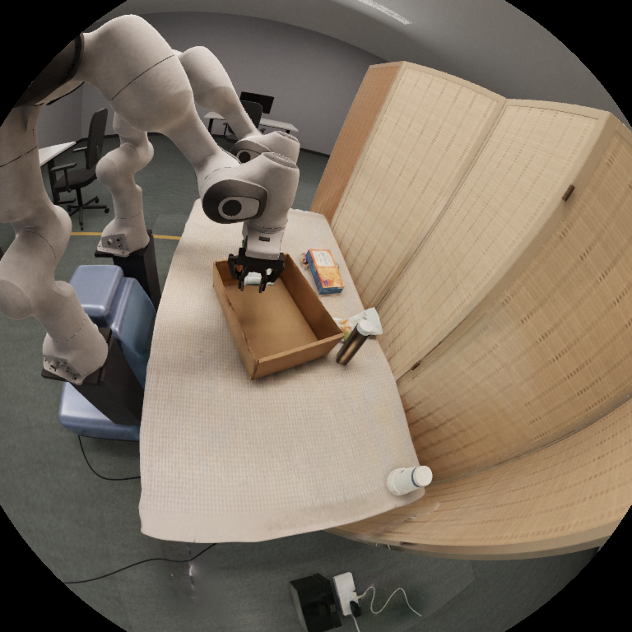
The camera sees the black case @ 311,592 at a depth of 620 mm.
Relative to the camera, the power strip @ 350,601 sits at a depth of 659 mm.
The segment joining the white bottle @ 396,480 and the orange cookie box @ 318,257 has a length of 807 mm.
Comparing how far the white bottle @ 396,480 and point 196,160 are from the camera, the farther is the white bottle @ 396,480.
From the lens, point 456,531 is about 337 mm away.
